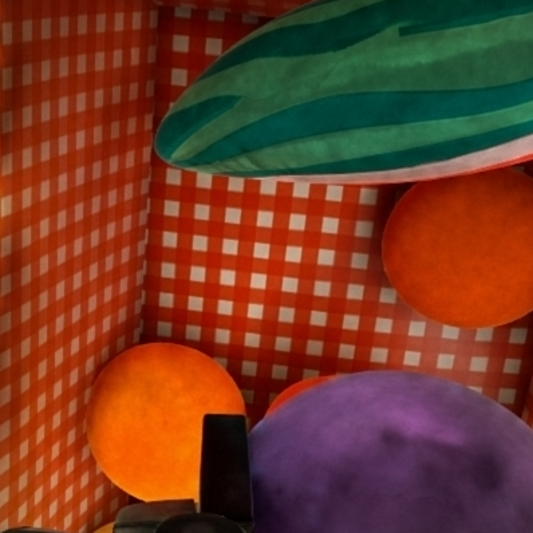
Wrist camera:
Prompt: By how much, and which way, is the plush tangerine @ (508, 226) off to the side of the gripper?
Response: right 5.2cm

Prompt: If the gripper were to line up with the green striped watermelon slice @ (488, 50), would it shift left or right?
Response: right

Prompt: Give the up/down error between the gripper's forward axis and the green striped watermelon slice @ (488, 50), measured in the wrist camera view.
Response: up 6.5cm

Prompt: Report the distance the green striped watermelon slice @ (488, 50) lies ahead of the fingertips along the gripper's heading.
Response: 6.4cm

